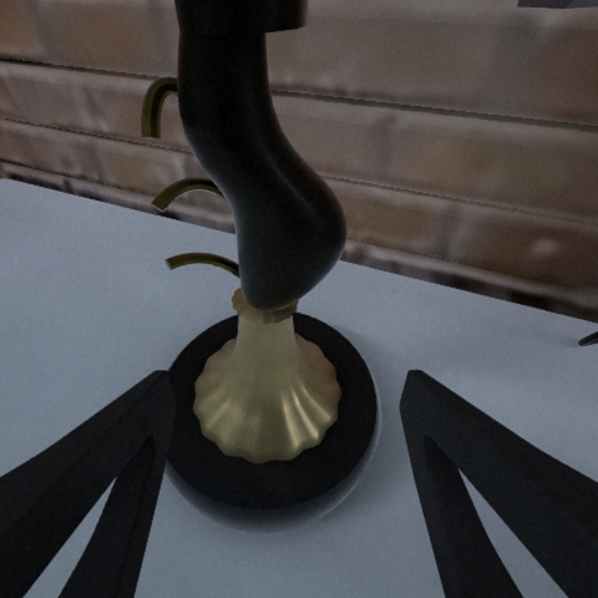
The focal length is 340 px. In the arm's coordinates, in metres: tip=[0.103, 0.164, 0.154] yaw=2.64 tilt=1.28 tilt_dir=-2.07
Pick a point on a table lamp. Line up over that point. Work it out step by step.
Table lamp: pixel (272, 373)
Going straight down, the gripper lands at: (287, 485)
Offset right in the image ≈ -0.006 m
Offset up in the image ≈ 0.041 m
Image right, in the arm's axes = (cos(yaw), sin(yaw)) = (cos(2.64), sin(2.64)) = (-0.877, 0.481)
Image up, in the arm's axes = (-sin(yaw), cos(yaw)) = (-0.481, -0.877)
Move = offset right × image right + offset up × image up = -0.006 × (-0.877, 0.481) + 0.041 × (-0.481, -0.877) = (-0.014, -0.039) m
Goal = tip + move = (0.103, 0.164) + (-0.014, -0.039) = (0.089, 0.125) m
Length of the move = √((-0.014)² + (-0.039)²) = 0.041 m
Lined up to begin with (within 0.02 m)? 0.041 ≥ 0.02, so no
